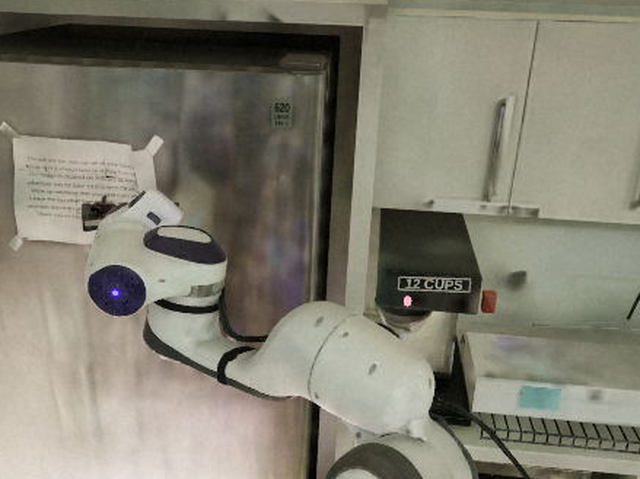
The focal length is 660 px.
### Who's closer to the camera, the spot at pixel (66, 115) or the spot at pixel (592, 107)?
spot at pixel (66, 115)

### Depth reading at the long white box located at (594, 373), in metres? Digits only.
1.60

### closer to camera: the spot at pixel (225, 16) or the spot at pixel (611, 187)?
spot at pixel (225, 16)

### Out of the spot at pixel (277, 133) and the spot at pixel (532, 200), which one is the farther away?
spot at pixel (532, 200)

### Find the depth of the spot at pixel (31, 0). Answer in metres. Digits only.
1.23

